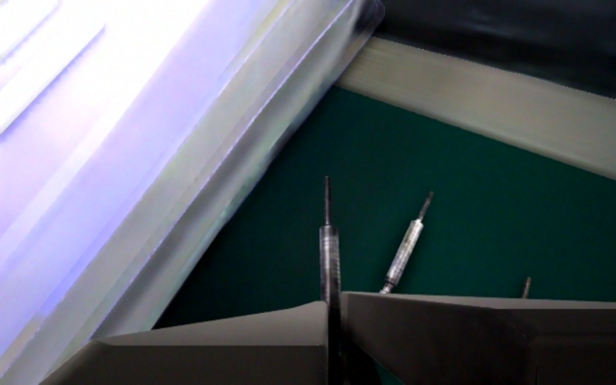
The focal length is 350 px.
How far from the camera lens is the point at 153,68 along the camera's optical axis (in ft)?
0.397

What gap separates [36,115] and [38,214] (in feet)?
0.170

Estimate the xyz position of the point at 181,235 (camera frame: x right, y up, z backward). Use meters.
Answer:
(-0.062, -0.021, -0.171)

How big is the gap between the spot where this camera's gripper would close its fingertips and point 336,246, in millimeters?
21

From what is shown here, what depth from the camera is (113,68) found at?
0.137 m

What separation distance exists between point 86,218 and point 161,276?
2.34 inches

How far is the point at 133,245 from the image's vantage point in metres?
0.149

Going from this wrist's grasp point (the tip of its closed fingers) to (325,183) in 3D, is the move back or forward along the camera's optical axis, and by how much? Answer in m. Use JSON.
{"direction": "forward", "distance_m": 0.020}

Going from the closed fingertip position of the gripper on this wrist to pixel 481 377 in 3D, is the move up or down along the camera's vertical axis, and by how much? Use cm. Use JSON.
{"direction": "up", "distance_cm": 2.2}

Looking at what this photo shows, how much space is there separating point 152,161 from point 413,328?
122 mm

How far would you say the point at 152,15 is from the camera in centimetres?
14.3

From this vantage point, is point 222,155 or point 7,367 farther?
point 222,155

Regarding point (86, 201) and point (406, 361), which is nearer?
point (406, 361)

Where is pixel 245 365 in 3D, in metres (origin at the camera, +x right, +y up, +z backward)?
(-0.004, -0.011, -0.022)

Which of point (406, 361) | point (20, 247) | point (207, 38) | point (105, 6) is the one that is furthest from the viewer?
point (105, 6)

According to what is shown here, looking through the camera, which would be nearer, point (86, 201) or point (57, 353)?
point (86, 201)

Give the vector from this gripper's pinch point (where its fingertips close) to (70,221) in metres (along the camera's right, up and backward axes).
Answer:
(-0.086, 0.026, -0.020)

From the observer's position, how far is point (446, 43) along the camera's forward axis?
0.679 feet

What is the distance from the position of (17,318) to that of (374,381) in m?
0.118

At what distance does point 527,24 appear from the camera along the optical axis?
0.199m

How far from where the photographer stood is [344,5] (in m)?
0.184

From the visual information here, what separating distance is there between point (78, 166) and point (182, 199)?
5.0 cm

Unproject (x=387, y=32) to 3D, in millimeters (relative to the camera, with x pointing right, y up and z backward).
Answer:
(50, 101, -221)

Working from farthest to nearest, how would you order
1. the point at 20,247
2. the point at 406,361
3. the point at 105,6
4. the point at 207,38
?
the point at 105,6
the point at 207,38
the point at 20,247
the point at 406,361

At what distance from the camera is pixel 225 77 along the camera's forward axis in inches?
5.66

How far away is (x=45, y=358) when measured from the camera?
138 millimetres

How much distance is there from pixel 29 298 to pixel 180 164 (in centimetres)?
7.0
